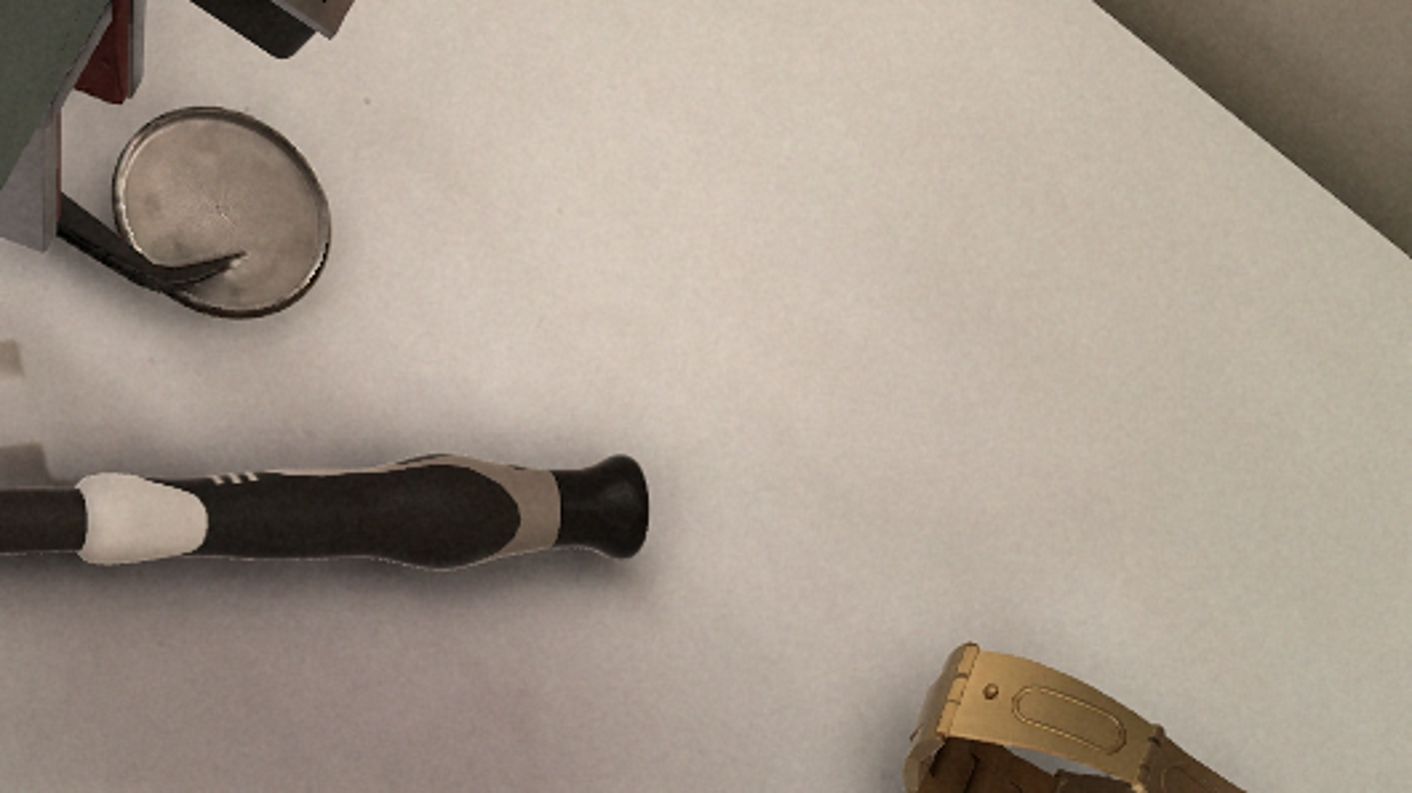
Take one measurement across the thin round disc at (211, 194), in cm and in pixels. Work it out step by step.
Physical span ≈ 4.0 cm
Edge pixels: (154, 120), (295, 303)
Span in pixels = √((295 − 154)² + (303 − 120)²) = 231 px
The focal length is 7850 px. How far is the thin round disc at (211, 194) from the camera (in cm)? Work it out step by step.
Depth = focal length × physical span / span in pixels = 7850 × 4.0 / 231 = 135.9 cm
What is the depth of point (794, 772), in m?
1.349
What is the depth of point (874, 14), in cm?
142.3
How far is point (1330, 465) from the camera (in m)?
1.416
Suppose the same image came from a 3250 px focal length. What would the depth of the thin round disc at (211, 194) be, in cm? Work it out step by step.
Depth = focal length × physical span / span in pixels = 3250 × 4.0 / 231 = 56.3 cm
